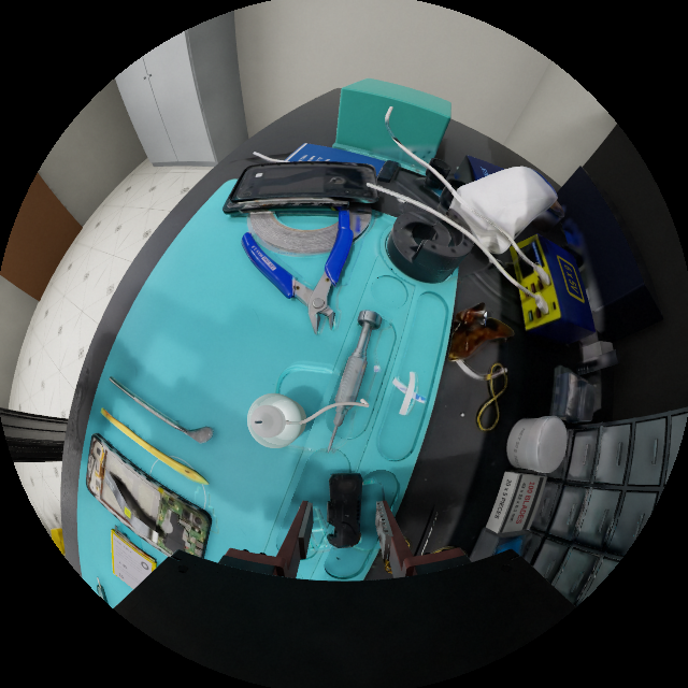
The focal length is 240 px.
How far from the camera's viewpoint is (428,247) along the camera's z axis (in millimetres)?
179

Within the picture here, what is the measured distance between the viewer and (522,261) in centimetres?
23.6

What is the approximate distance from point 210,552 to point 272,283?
9.77 inches

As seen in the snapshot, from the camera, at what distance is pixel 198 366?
0.179 metres

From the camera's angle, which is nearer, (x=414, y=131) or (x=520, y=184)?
(x=520, y=184)

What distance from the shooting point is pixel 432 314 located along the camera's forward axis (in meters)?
0.214

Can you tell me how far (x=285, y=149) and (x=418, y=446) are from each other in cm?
42.5

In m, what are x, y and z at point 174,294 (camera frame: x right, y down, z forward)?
(-0.167, -0.049, 0.195)

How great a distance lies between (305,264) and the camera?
0.708 ft

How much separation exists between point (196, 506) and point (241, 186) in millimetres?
319

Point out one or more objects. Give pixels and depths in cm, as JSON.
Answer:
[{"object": "black notched block", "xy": [340, 500], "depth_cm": 15.2}, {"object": "white jar", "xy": [546, 455], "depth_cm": 14.2}, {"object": "phone back cover", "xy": [282, 174], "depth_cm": 22.1}, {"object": "white dropper bottle", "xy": [271, 425], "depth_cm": 10.5}]

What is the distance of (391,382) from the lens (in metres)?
0.188

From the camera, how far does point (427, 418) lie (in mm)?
182

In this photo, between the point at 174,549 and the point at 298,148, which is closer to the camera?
the point at 174,549

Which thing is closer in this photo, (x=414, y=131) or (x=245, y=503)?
(x=245, y=503)

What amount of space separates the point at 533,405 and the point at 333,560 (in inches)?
9.78

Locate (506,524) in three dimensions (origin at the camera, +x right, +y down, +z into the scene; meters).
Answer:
(0.151, 0.167, 0.144)

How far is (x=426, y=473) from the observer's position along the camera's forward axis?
0.175m
